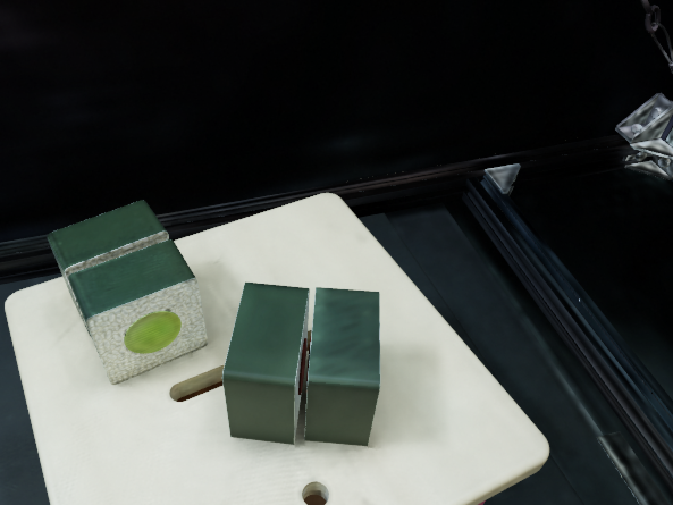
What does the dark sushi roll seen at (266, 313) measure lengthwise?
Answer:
5.0 centimeters
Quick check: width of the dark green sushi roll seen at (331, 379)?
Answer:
2.0 centimeters
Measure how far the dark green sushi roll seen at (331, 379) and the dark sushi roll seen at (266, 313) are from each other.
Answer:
3.0 centimeters
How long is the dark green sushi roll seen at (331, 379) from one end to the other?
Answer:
4.9 centimeters
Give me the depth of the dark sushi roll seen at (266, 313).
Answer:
18.1 centimeters
